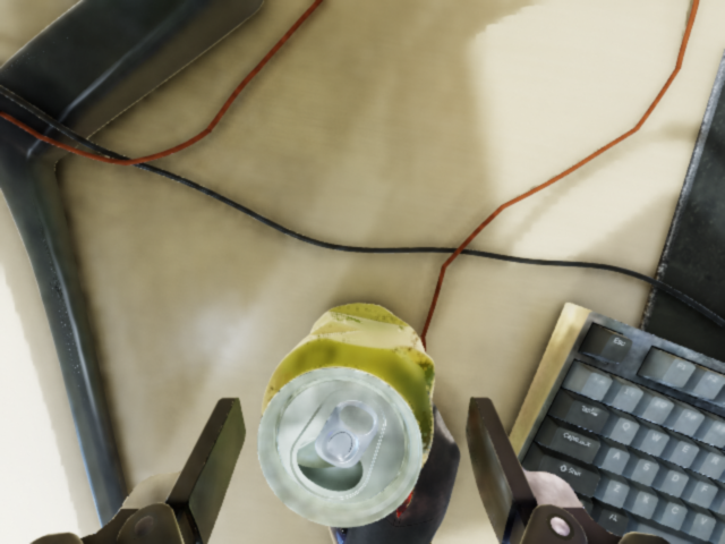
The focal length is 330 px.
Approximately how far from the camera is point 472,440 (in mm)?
118

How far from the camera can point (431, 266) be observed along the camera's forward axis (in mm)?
217

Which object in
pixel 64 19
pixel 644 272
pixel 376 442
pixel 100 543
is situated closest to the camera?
pixel 100 543

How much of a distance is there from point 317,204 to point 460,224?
0.311 feet

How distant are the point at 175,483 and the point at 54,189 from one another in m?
0.212

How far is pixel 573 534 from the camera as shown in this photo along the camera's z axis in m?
0.076

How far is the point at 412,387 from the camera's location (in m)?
0.113

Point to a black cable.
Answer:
(143, 167)

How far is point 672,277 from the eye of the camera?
0.215m

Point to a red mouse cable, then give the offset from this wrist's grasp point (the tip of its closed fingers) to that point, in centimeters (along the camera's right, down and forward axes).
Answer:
(696, 3), offset (20.5, -21.2, 6.2)

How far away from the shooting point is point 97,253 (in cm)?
21.4

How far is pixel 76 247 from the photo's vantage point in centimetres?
21.4

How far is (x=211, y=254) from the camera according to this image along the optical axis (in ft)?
0.705

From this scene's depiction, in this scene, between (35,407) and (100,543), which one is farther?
(35,407)

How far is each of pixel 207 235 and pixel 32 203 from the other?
10.1 centimetres

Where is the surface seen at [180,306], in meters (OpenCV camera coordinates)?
(-0.121, 0.023, 0.217)

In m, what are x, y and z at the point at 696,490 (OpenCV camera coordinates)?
(0.198, 0.130, 0.194)

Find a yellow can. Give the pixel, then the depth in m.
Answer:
(344, 440), 0.106 m

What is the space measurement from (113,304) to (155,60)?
0.501ft

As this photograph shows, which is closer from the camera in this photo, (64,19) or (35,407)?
(64,19)
